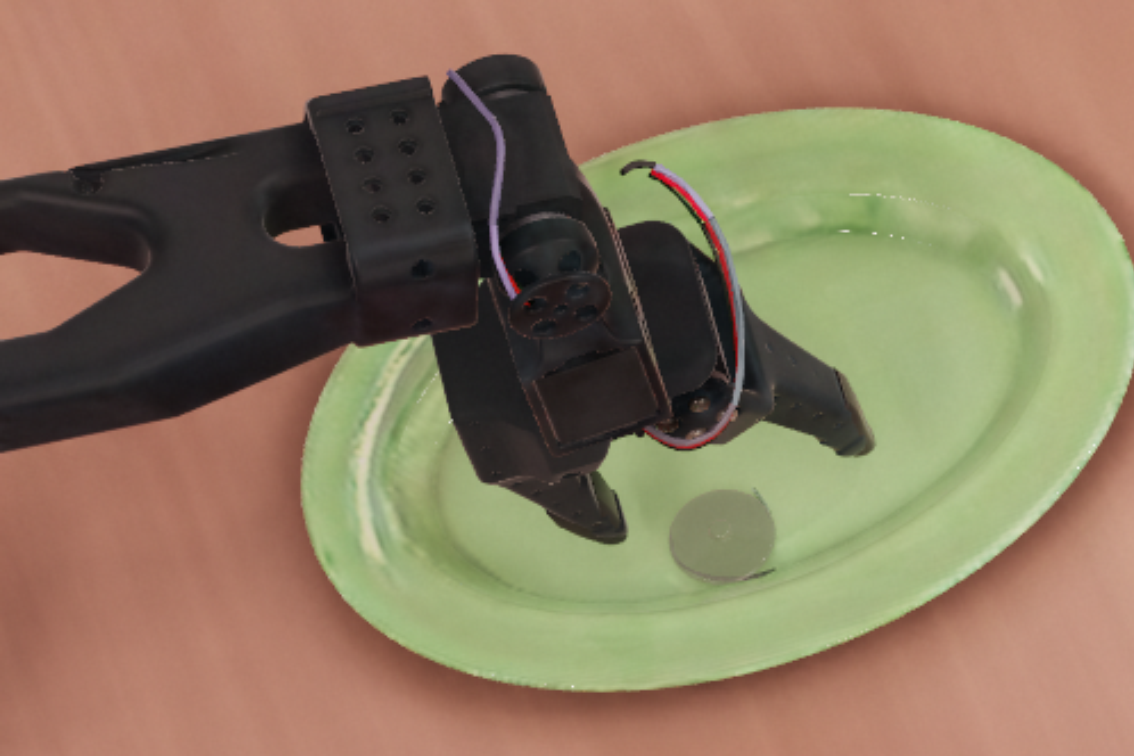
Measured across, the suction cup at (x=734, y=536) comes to 0.03 meters.
